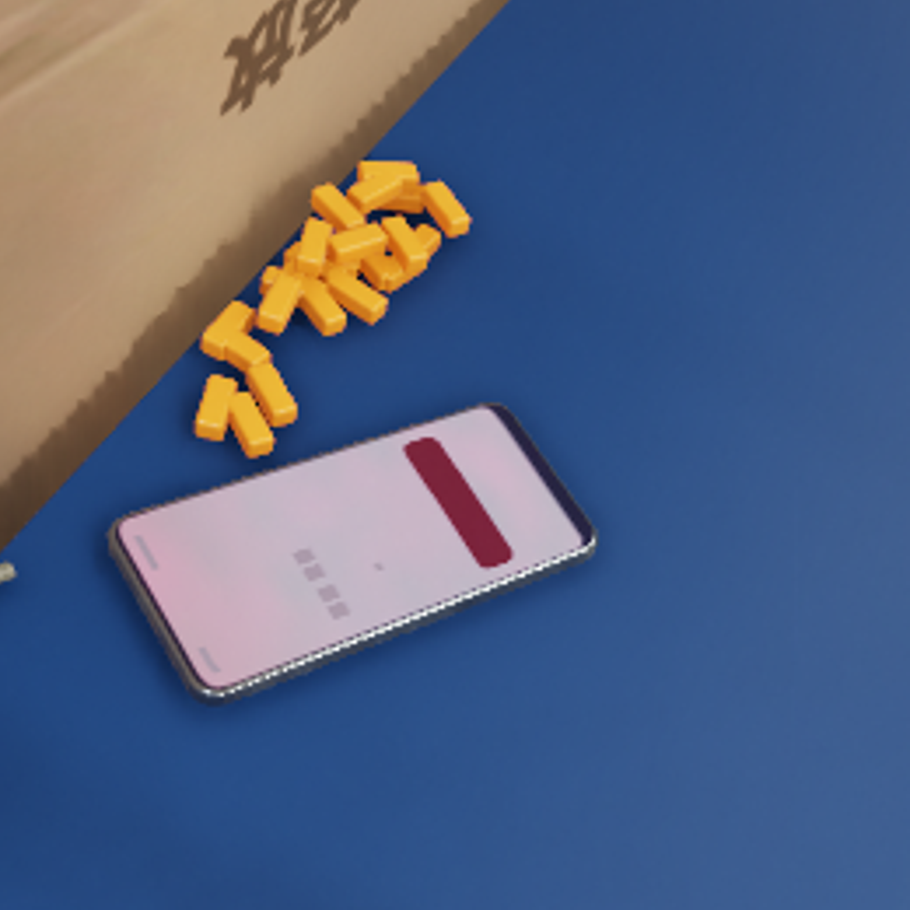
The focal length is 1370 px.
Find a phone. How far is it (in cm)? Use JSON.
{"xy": [253, 617], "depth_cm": 44.1}
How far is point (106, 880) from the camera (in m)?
0.393
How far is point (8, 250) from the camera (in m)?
0.407
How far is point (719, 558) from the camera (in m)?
0.521
